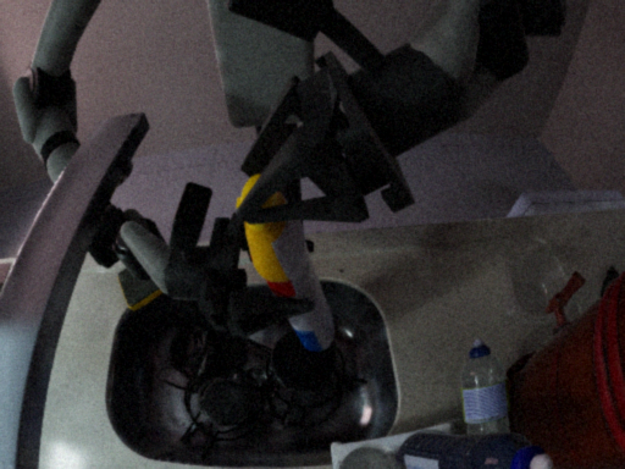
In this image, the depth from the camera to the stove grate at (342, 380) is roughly 0.47 meters.
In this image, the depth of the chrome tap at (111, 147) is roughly 0.11 meters.
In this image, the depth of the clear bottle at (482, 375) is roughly 0.29 meters.
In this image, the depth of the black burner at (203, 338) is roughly 0.54 meters.
